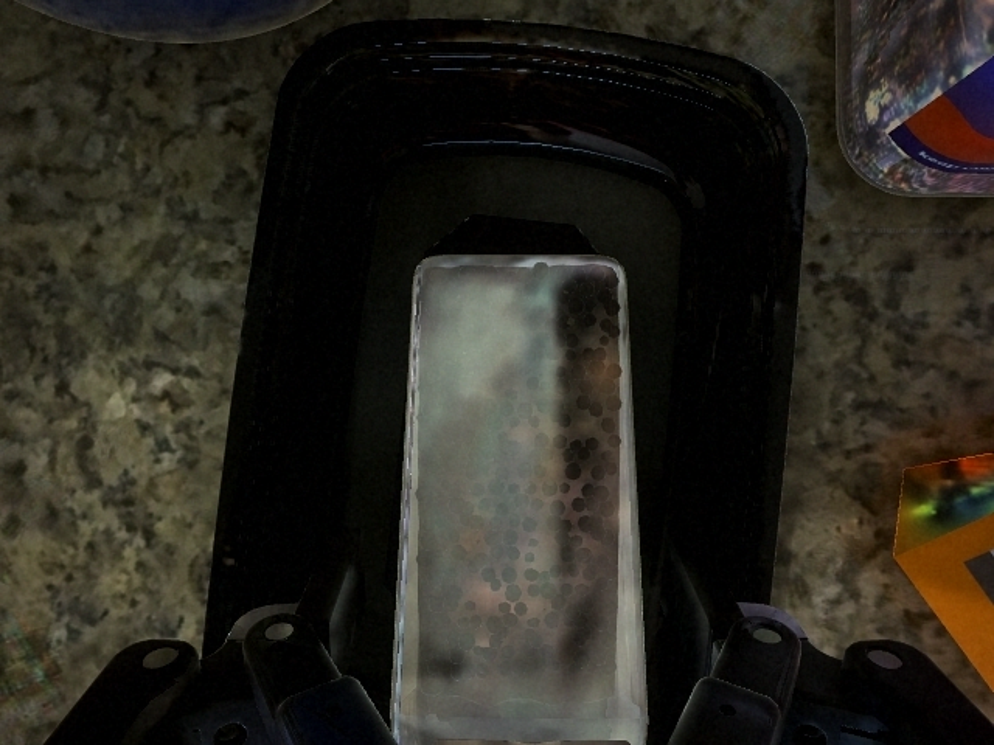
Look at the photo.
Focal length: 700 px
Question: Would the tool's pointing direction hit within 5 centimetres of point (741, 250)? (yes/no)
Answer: no

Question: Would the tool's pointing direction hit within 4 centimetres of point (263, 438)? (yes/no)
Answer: no

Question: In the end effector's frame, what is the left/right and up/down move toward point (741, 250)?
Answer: 2.6 inches to the right and 2.7 inches up

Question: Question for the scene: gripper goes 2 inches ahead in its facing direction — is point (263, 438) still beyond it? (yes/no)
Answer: no

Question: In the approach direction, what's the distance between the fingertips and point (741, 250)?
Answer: 1.8 inches

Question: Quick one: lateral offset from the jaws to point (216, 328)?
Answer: 3.9 inches to the left

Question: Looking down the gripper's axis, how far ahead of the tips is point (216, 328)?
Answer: 2.8 inches

